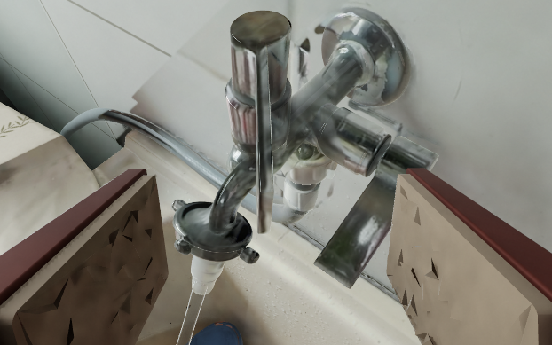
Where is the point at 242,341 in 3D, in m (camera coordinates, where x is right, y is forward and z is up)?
(-0.050, 0.533, -0.258)

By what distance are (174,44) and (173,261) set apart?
0.272 m

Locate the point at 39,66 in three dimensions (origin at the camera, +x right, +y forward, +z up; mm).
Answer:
(-377, 586, 169)

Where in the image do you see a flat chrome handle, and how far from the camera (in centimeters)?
(358, 231), 14.0 centimeters

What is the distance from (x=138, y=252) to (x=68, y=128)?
53.5 cm

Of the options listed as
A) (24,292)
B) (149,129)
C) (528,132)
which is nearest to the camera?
(24,292)

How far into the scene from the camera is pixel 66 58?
0.479 meters

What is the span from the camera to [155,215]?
0.065m

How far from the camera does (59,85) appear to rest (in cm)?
58.6

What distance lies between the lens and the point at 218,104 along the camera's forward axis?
0.305 metres

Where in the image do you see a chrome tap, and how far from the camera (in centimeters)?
[352, 63], 17.0 centimeters

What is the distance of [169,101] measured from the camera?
36.4cm

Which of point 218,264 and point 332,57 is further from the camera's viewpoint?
point 332,57

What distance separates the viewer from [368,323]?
0.323 m

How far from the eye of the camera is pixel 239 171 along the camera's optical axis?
0.437 feet

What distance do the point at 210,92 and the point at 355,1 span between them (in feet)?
0.534

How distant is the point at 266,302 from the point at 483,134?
0.323 metres

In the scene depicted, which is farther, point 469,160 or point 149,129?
point 149,129

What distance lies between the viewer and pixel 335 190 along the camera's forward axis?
277 mm
